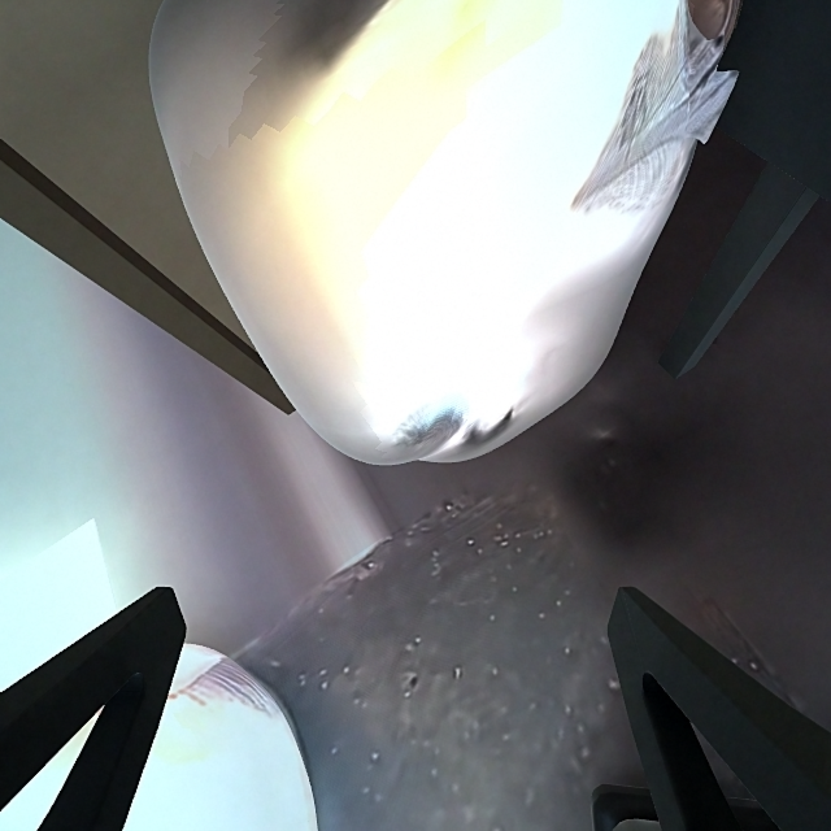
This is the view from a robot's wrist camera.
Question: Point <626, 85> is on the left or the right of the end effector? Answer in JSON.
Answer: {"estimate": "right"}

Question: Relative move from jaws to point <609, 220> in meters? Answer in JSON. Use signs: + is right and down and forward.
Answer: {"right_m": 0.175, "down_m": -0.039, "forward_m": 0.376}

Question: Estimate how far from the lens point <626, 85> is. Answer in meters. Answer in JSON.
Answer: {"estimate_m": 0.305}

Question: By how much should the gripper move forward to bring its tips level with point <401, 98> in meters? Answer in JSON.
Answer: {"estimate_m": 0.237}

